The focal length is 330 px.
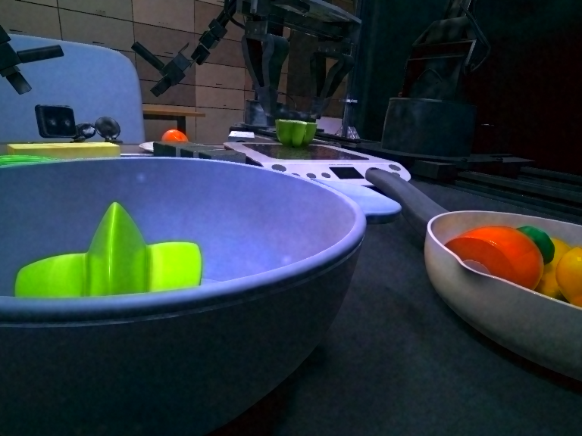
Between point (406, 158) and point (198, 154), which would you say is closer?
point (198, 154)

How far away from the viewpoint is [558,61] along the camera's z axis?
50.3 cm

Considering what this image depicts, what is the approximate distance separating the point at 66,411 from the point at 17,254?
8.9 cm

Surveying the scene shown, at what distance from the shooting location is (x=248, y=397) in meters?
0.069

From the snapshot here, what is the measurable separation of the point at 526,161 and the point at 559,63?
150 mm

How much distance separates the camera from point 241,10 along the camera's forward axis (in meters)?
0.317

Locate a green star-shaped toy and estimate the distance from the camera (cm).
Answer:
(289, 138), 38.6 cm

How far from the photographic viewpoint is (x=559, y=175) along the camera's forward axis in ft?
1.577

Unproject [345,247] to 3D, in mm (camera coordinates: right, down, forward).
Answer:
(11, 6, 69)

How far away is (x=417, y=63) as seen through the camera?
49.5 cm

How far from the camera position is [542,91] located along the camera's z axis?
52.4 centimetres

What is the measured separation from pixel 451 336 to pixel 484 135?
502 mm

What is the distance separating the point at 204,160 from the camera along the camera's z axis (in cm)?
15.3

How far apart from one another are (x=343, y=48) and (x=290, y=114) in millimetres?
551

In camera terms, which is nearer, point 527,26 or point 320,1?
point 320,1

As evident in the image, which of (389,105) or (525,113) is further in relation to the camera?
(525,113)

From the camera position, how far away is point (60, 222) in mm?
130

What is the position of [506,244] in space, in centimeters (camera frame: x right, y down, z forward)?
(8.4, 1.0, 13.0)
